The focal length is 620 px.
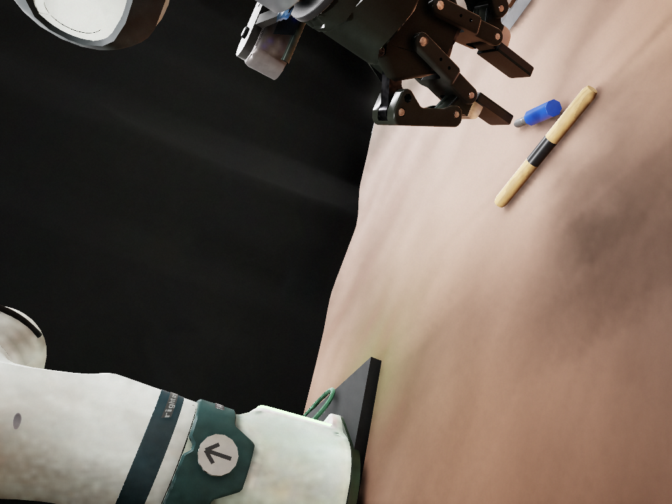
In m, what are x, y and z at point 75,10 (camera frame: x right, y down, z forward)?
(-0.148, -0.137, 0.351)

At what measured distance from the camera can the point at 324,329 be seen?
2.962 feet

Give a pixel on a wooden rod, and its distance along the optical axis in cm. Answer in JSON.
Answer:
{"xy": [535, 159], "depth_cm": 45.4}

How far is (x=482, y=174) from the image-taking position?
1.844 feet

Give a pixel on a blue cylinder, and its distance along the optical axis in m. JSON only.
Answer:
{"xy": [536, 113], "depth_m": 0.470}

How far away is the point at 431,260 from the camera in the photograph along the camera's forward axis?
59.8 cm

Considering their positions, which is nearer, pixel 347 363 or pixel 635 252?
pixel 635 252

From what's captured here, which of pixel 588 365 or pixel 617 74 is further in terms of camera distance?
pixel 617 74

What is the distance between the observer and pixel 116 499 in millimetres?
486

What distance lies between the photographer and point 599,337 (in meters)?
0.319

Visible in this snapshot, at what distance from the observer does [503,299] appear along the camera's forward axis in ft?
1.416

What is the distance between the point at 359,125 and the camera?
118.2cm

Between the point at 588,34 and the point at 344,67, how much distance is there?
0.827m

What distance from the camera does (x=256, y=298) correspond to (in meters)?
0.889

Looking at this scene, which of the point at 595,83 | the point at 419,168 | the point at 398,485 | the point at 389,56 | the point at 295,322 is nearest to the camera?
the point at 389,56

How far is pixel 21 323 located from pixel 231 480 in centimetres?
24.7

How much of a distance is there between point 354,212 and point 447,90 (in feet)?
1.881

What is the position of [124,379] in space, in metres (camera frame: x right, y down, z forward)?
(-0.182, 0.110, 0.532)

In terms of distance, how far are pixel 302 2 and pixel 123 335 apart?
0.537 meters
